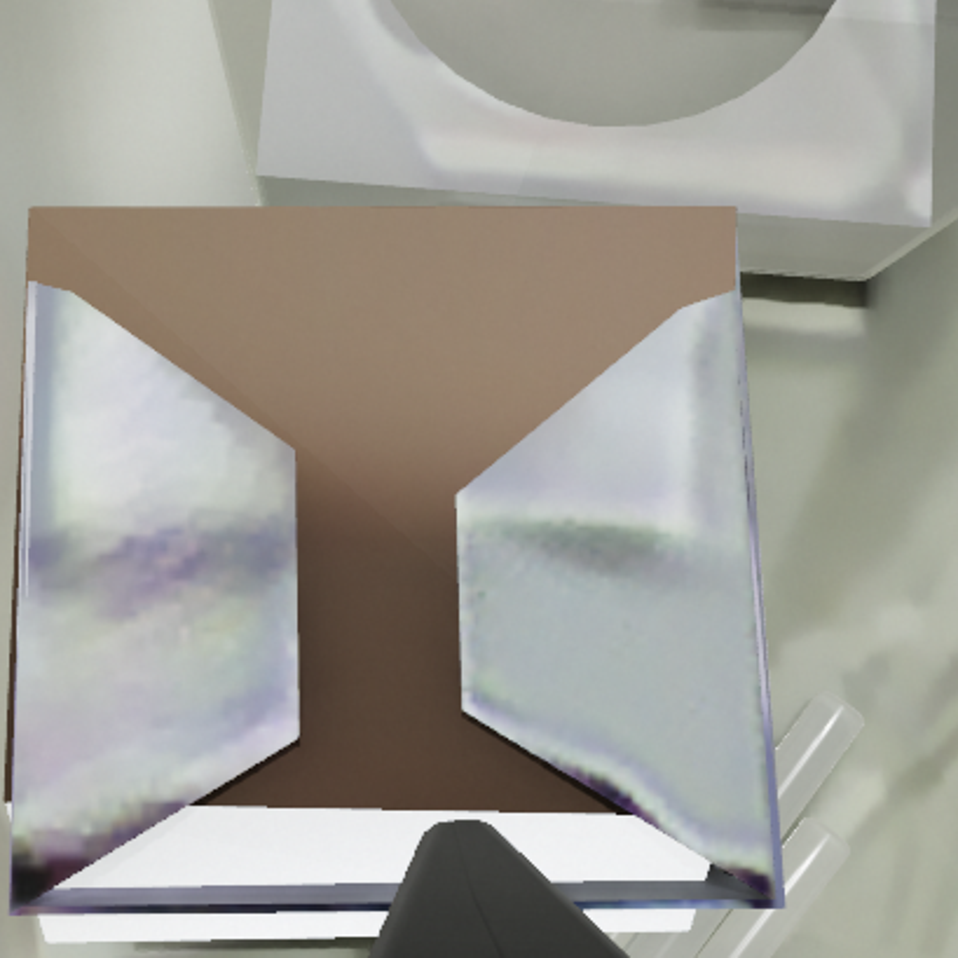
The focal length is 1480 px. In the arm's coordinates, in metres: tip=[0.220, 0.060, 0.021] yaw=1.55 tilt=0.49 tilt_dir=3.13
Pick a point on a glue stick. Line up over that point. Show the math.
Glue stick: at (813, 753)
Going straight down, the gripper lands at: (425, 814)
Offset right in the picture ≈ 0.056 m
Offset up in the picture ≈ 0.002 m
Picture right, in the arm's axes = (cos(yaw), sin(yaw)) = (cos(1.55), sin(1.55)) = (0.021, 1.000)
Picture up, in the arm's axes = (-sin(yaw), cos(yaw)) = (-1.000, 0.021)
Move = offset right × picture right + offset up × picture up = 0.056 × (0.021, 1.000) + 0.002 × (-1.000, 0.021) = (-0.001, 0.056) m
Goal = tip + move = (0.220, 0.060) + (-0.001, 0.056) = (0.219, 0.116) m
Length of the move = √((-0.001)² + 0.056²) = 0.056 m
Lined up already (within 0.02 m)? 0.056 ≥ 0.02, so no
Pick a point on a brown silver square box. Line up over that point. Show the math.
Brown silver square box: at (425, 556)
Going straight down, the gripper lands at: (425, 814)
Offset right in the picture ≈ 0.000 m
Offset up in the picture ≈ 0.026 m
Picture right, in the arm's axes = (cos(yaw), sin(yaw)) = (cos(1.55), sin(1.55)) = (0.021, 1.000)
Picture up, in the arm's axes = (-sin(yaw), cos(yaw)) = (-1.000, 0.021)
Move = offset right × picture right + offset up × picture up = 0.000 × (0.021, 1.000) + 0.026 × (-1.000, 0.021) = (-0.026, 0.001) m
Goal = tip + move = (0.220, 0.060) + (-0.026, 0.001) = (0.194, 0.061) m
Length of the move = √((-0.026)² + 0.001²) = 0.026 m
Lined up already (within 0.02 m)? 0.026 ≥ 0.02, so no
